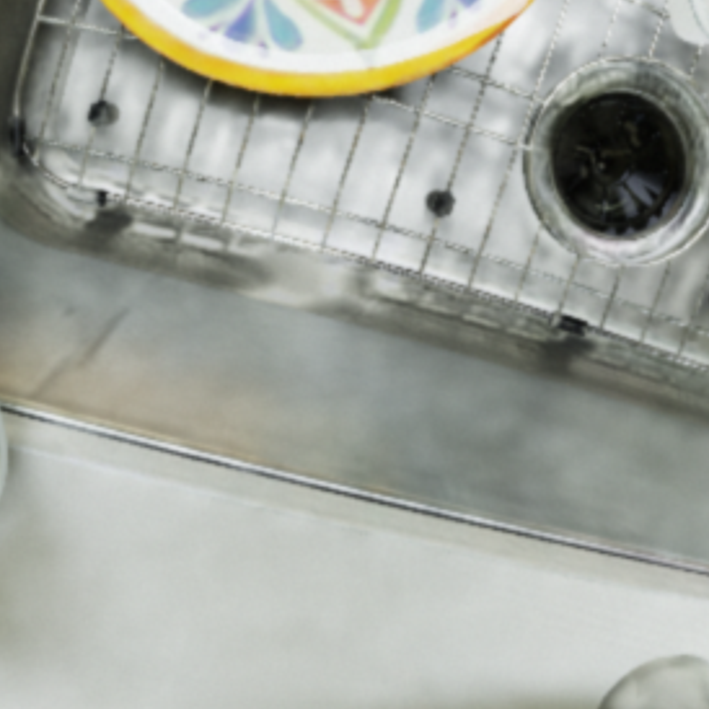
Q1. quick check: point (x=648, y=205) or point (x=495, y=1) closer to cam?
A) point (x=648, y=205)
B) point (x=495, y=1)
A1. B

Q2. distance camera point (x=417, y=275)
A) 16.9 inches
B) 10.6 inches
A2. A

Q3. Tell me the distance from the viewpoint to point (x=11, y=84).
A) 4.5 inches
B) 29.6 inches
C) 8.4 inches
D) 15.8 inches
A3. D

Q4. Checking: how far is point (x=461, y=327) from the sink grid at (x=573, y=324)?
A) 2.4 inches
B) 1.7 inches
A4. A

Q5. In the actual world, point (x=9, y=360) is how far from point (x=417, y=275)?
A) 25.0 inches
B) 9.1 inches
C) 15.0 inches
A5. B

